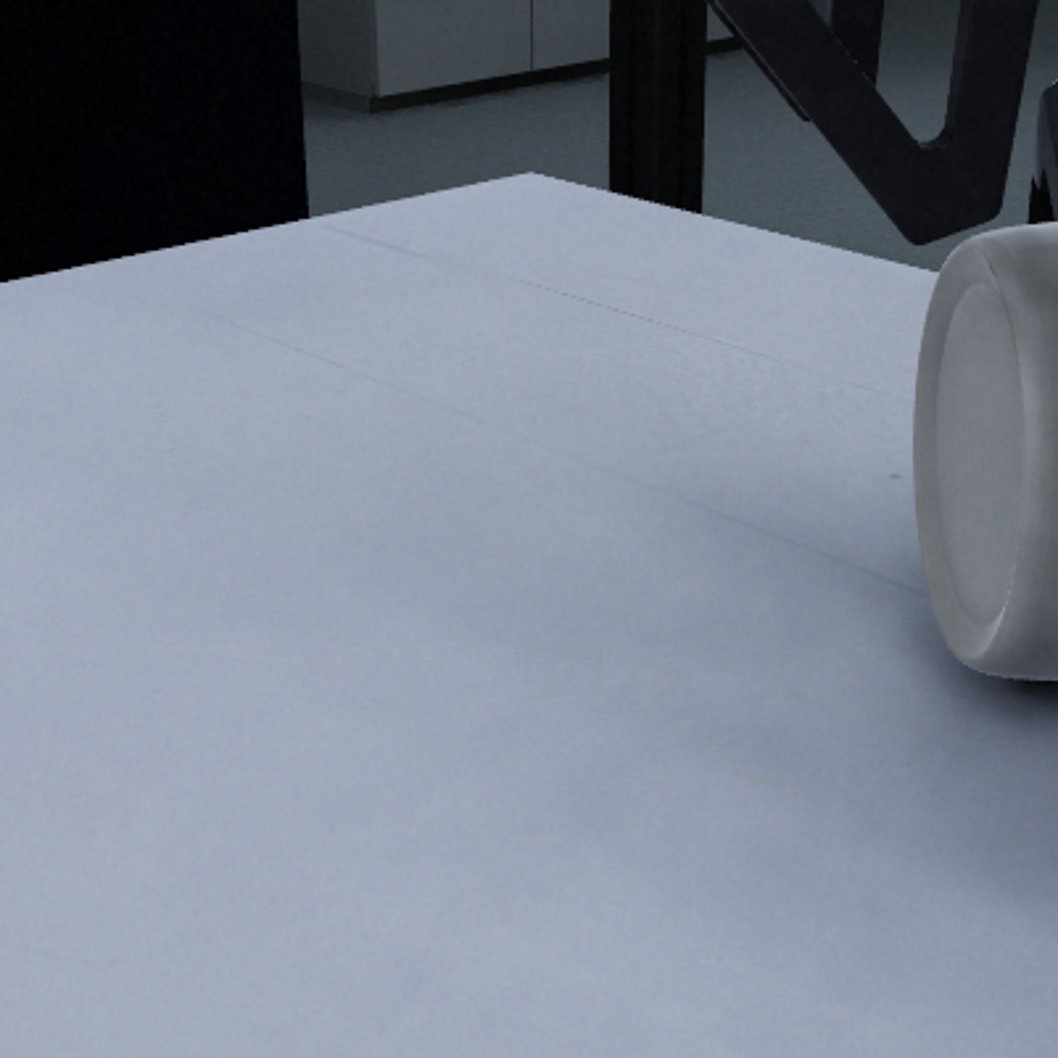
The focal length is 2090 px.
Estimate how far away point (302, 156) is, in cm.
217.1
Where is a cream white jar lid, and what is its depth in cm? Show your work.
Pixel: (1038, 455)
Edges: (1031, 224), (1031, 680)
Apparent span = 680 − 224 = 456 px
Physical span ≈ 7.9 cm
Depth = focal length × physical span / apparent span = 2090 × 7.9 / 456 = 36.2 cm
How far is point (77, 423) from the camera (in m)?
0.53
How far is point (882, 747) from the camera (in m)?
0.37
